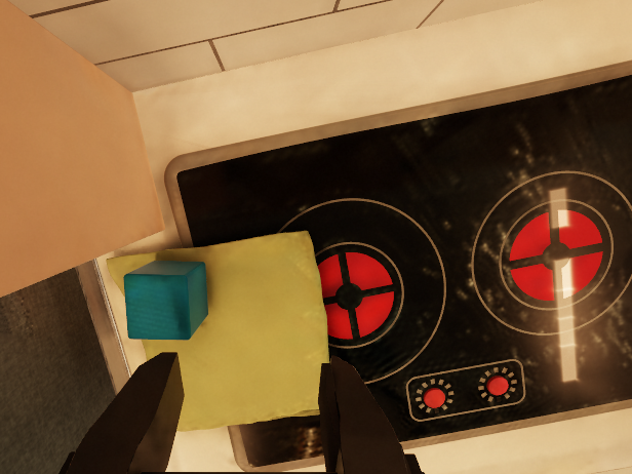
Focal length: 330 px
[request] Please find the distance between the blue block and the gripper's fingertips.
(A) 5 cm
(B) 1 cm
(C) 2 cm
[reply] (A) 5 cm
[request] Determine the left-right offset of the spot at pixel (565, 79) from the fingertips.
(A) right: 16 cm
(B) left: 16 cm
[reply] (A) right: 16 cm
[request] Before grasping the spot at pixel (178, 80), should you move the gripper right?
(A) No
(B) Yes
[reply] (A) No
[request] Along the direction of approach, how far does the spot at pixel (565, 79) lie ahead of the tips?
(A) 4 cm
(B) 20 cm
(C) 9 cm
[reply] (C) 9 cm
[request] Check whether the spot at pixel (320, 275) lies right of the TCP.
(A) Yes
(B) No
[reply] (A) Yes
[request] Suppose you drive the end effector forward by 17 cm. Would you still come up short of the spot at pixel (178, 80)?
(A) Yes
(B) No
[reply] (B) No
